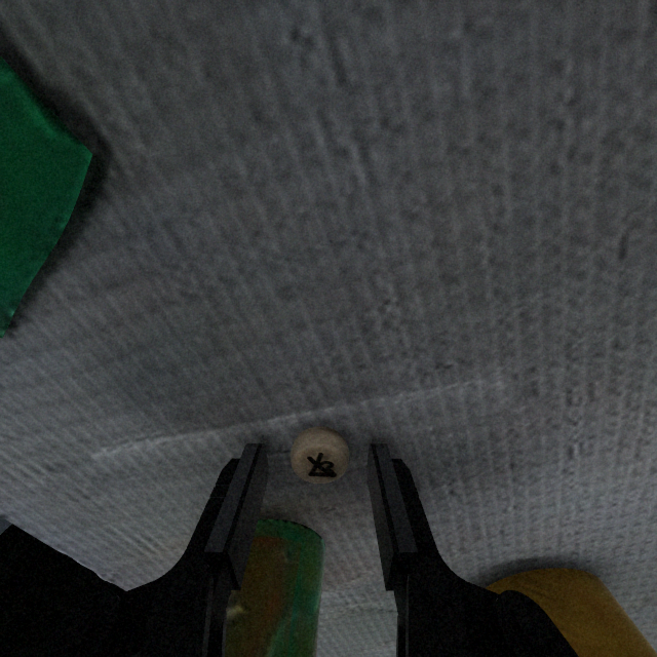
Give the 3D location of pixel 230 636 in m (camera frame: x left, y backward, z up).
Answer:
(0.040, -0.098, -0.127)

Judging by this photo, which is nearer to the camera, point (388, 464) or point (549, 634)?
point (549, 634)

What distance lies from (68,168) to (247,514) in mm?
114

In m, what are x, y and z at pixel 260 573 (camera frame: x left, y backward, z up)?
(0.033, -0.114, -0.117)

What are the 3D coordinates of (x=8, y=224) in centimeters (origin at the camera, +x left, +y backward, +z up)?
(9.3, -7.0, 3.0)

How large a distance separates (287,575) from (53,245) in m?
0.16

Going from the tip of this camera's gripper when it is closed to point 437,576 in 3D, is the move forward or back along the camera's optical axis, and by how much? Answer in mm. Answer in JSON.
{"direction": "back", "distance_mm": 40}

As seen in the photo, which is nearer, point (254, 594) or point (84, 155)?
point (84, 155)

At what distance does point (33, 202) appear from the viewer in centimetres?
6.8

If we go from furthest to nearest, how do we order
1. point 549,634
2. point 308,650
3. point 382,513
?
point 308,650 → point 382,513 → point 549,634

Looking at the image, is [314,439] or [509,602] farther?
[314,439]

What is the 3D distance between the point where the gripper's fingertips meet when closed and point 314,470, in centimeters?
0.3

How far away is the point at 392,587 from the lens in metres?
0.07

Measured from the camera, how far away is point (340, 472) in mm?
101

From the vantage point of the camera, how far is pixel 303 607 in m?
0.11

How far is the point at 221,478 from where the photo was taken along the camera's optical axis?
0.09 m

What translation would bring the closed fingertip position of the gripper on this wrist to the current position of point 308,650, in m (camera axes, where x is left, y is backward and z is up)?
(0.004, -0.004, -0.081)

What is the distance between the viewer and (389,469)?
8.6 cm

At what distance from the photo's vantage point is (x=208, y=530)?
0.07m

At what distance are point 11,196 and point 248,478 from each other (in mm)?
109

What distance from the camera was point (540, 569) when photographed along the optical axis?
152 mm

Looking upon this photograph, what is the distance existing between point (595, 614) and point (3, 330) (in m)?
0.31

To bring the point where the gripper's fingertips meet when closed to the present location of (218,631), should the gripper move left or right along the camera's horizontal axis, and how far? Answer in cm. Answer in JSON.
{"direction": "left", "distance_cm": 2.5}

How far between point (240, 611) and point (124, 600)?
7.3 cm

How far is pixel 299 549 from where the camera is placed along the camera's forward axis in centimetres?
12.5

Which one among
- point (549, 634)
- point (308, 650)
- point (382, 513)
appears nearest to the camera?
point (549, 634)

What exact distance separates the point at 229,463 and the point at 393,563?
0.06 m
